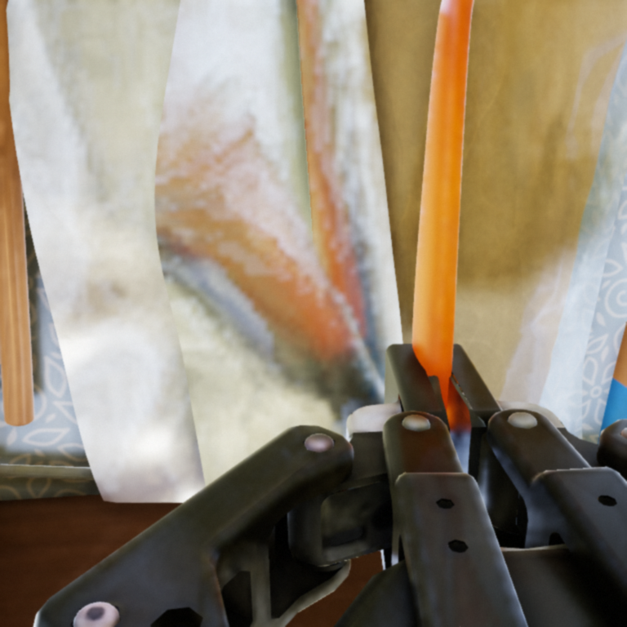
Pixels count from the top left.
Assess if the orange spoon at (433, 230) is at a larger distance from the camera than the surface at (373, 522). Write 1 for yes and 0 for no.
1
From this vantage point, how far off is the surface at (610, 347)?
roughly 0.233 m
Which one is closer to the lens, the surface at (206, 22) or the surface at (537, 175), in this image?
the surface at (206, 22)
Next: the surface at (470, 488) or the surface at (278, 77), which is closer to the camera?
the surface at (470, 488)
